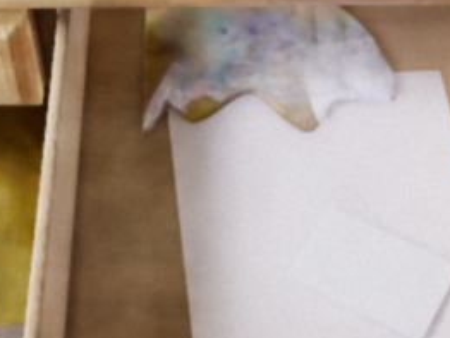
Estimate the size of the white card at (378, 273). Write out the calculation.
Physical span ≈ 9.4 cm
Edges: (309, 238), (439, 304)
Span in pixels = √((439 − 309)² + (304 − 238)²) = 146 px
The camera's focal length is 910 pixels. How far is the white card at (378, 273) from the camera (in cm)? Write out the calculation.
Depth = focal length × physical span ÷ span in pixels = 910 × 9.4 ÷ 146 = 58.6 cm
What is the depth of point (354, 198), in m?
0.65
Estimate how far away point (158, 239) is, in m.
0.64
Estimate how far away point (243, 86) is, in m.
0.70
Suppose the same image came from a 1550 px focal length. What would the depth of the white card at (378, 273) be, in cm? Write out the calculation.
Depth = focal length × physical span ÷ span in pixels = 1550 × 9.4 ÷ 146 = 99.8 cm
